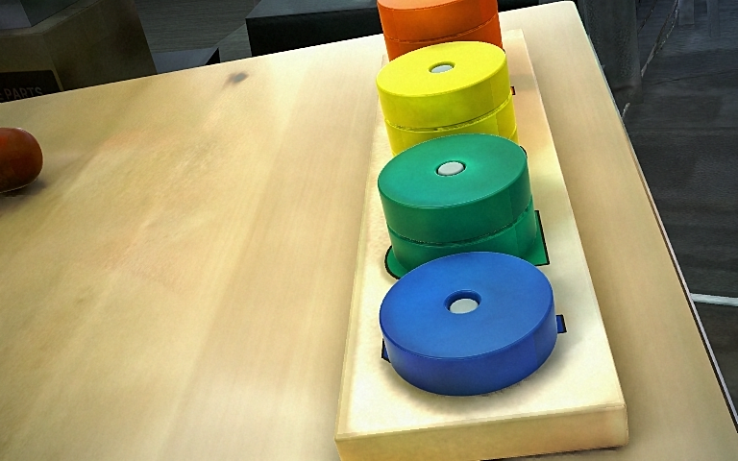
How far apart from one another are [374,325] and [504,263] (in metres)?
0.033

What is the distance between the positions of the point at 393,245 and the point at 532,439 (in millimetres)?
66

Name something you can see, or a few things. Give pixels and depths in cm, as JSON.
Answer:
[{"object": "green disc", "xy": [413, 192], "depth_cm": 20.5}, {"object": "blue toy disc", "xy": [511, 339], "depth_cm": 16.8}, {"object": "yellow disc", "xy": [400, 92], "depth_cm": 23.1}]

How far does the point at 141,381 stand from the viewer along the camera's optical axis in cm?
21.9

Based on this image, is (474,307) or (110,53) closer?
(474,307)

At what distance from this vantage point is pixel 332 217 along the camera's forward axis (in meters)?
0.270

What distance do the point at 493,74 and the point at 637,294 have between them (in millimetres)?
69

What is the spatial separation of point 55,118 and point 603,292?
0.294m

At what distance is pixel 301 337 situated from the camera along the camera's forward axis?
220mm

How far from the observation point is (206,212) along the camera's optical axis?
0.955 ft

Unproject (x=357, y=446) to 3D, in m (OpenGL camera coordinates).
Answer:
(-0.002, -0.043, -0.171)

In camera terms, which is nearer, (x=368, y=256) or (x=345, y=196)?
(x=368, y=256)

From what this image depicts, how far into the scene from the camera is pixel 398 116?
235mm

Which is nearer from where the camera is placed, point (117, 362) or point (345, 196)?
point (117, 362)

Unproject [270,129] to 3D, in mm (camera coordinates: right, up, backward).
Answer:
(-39, 40, -340)

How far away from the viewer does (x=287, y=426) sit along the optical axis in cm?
19.3

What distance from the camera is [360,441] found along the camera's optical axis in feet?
0.559

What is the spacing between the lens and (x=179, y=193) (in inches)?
12.13
